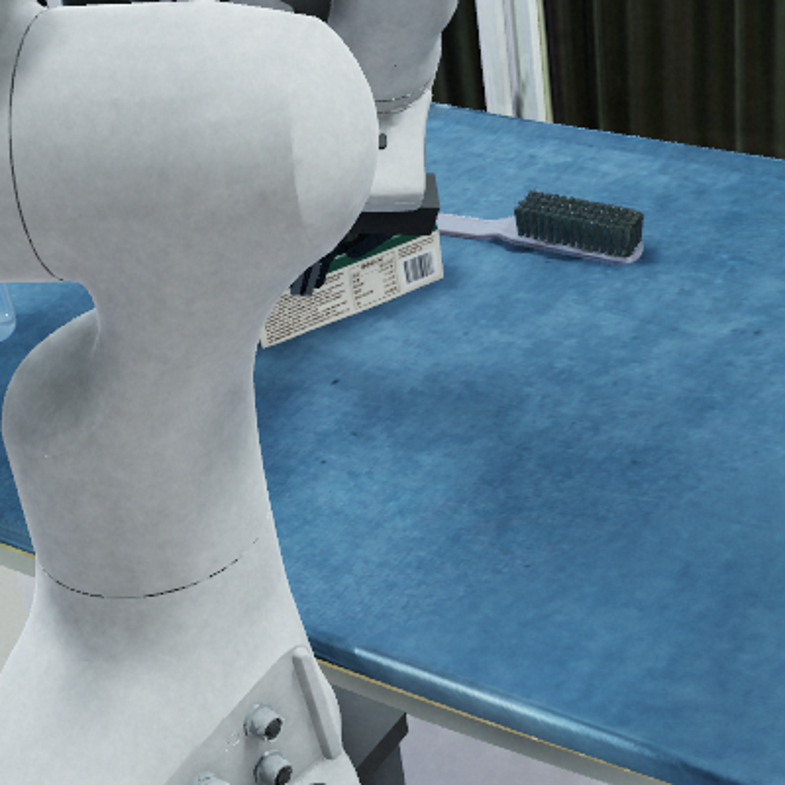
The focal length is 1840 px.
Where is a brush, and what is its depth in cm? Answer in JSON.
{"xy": [536, 224], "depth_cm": 131.1}
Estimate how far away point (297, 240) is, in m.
0.706
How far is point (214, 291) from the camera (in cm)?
72.0
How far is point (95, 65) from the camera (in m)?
0.693
